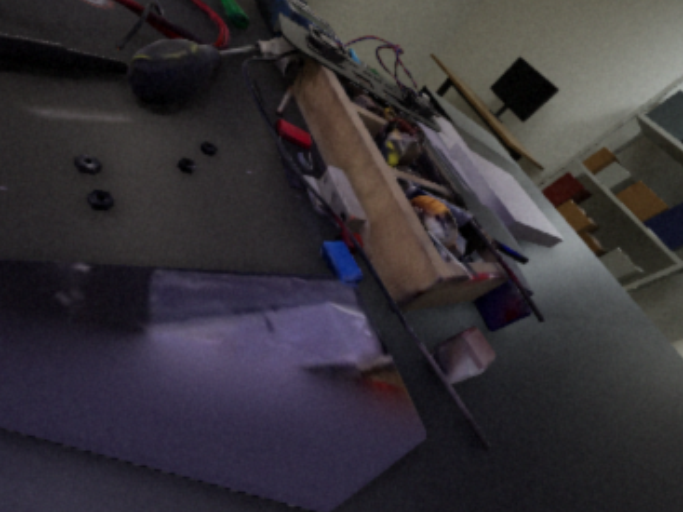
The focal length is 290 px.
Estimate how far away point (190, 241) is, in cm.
14.0
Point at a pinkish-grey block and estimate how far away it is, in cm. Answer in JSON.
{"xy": [458, 365], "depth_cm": 17.5}
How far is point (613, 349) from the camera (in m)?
0.44
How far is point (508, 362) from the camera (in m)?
0.24
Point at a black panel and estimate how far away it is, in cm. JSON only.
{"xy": [296, 34], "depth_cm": 27.1}
